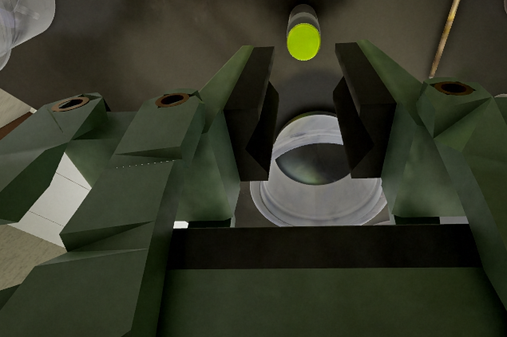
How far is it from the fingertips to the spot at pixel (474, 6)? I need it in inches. 5.7
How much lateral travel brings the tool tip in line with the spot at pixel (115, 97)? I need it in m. 0.151 left
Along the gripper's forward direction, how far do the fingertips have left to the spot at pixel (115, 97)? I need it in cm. 9.5
